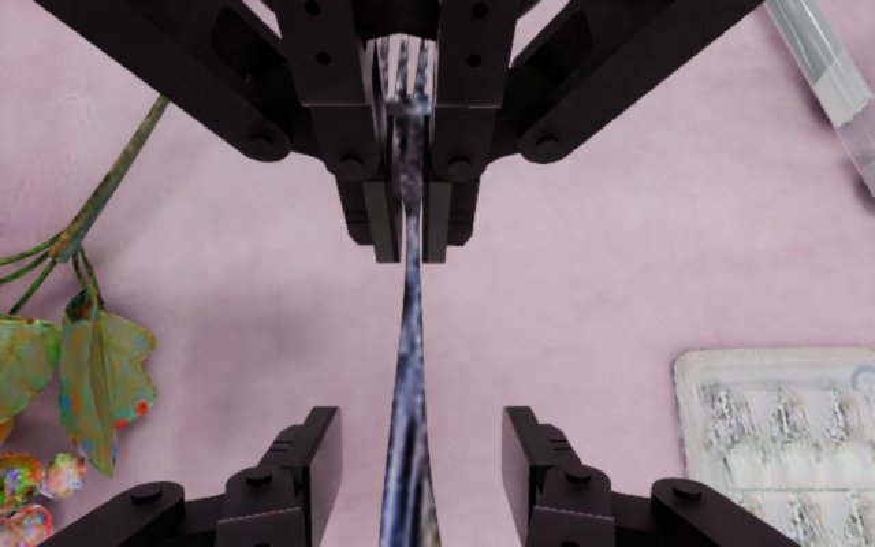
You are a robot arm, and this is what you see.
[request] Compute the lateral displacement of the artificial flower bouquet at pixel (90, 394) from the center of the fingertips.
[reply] From here, 13.7 cm to the left.
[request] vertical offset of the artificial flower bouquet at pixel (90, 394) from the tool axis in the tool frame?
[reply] For the arm to point straight at the artificial flower bouquet at pixel (90, 394), its up/down shift in the gripper's own frame is 1.5 cm down.
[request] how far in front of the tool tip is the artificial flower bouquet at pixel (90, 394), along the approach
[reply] I'd say 8.5 cm.
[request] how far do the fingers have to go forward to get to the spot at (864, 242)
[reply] Approximately 13.9 cm.
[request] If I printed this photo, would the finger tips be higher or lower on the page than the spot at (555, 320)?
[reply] The finger tips are lower in the photo.
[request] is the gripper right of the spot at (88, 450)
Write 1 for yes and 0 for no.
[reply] 1
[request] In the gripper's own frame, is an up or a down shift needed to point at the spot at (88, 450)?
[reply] In the end effector's frame, pointing straight at the spot at (88, 450) requires the gripper to move down.
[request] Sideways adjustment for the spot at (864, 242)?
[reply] Roughly 22.3 cm to the right for the spot at (864, 242).
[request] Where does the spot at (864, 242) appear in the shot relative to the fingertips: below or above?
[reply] In the shot, the spot at (864, 242) is above the fingertips.
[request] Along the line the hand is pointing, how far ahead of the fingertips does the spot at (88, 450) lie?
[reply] 7.4 cm forward.
